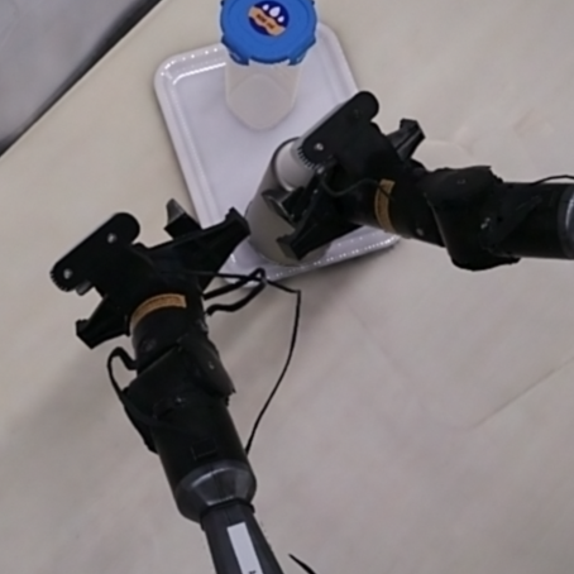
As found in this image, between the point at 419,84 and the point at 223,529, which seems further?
the point at 419,84

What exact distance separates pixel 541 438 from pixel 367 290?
0.21m

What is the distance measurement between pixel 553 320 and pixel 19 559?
546 millimetres

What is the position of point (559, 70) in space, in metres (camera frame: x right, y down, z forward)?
(0.278, -0.221, 1.540)

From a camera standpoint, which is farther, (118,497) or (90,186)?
(90,186)

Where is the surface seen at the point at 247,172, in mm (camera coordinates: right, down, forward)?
(-39, -113, 1479)

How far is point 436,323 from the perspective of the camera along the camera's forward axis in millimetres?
1443

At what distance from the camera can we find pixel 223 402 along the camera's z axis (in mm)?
1054

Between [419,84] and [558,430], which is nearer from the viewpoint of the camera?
[558,430]

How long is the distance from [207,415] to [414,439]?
414 mm

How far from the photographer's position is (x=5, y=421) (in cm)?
138.5

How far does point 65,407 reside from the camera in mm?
1393

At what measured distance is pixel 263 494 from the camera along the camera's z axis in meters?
1.38

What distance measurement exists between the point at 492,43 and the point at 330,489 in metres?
0.49

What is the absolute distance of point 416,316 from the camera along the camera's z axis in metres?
1.44

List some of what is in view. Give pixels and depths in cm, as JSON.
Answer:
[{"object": "blue lid", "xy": [281, 30], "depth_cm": 133.9}]

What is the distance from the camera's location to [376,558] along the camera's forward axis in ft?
4.49

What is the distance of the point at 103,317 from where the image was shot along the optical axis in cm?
120.9
